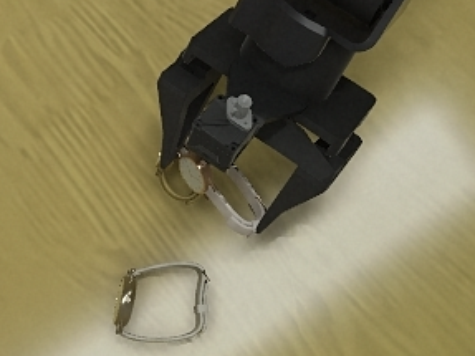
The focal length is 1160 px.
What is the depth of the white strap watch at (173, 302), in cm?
76.0
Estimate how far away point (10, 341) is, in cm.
76.1
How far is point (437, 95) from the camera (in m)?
0.770
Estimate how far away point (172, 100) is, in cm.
66.4
